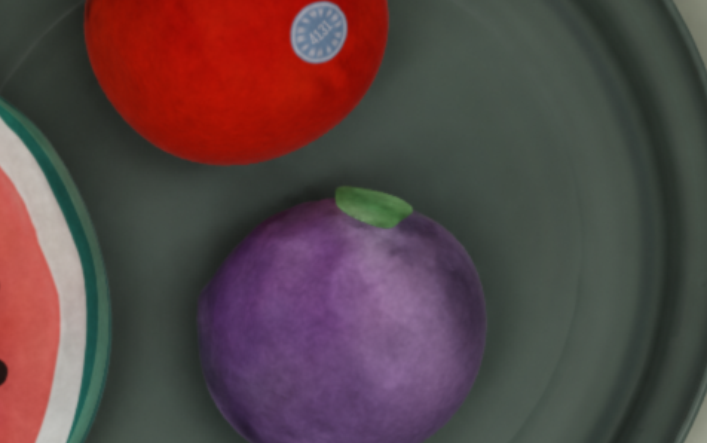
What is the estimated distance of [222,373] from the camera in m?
1.003

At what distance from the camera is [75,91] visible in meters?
1.056

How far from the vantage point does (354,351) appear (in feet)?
3.227

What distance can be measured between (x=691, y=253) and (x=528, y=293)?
4.7 centimetres

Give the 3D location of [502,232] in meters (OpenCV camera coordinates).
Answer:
(0.041, 0.003, 1.051)

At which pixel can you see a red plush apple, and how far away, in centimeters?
(244,49), 97.4 centimeters

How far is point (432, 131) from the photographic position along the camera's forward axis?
1056mm

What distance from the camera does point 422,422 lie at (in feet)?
3.282

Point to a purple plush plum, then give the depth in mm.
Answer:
[358, 271], 988 mm

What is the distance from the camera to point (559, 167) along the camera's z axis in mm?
1054

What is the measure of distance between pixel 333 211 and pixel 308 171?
0.051 metres

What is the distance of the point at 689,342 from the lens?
3.365ft

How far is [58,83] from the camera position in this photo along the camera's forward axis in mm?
1056

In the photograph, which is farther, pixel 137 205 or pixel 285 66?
pixel 137 205

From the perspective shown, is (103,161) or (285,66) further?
(103,161)

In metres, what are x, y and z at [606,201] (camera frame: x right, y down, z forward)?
(0.070, -0.006, 1.052)

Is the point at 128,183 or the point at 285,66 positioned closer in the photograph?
the point at 285,66

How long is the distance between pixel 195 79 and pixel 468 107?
0.108 metres

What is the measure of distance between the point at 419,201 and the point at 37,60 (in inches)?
4.46
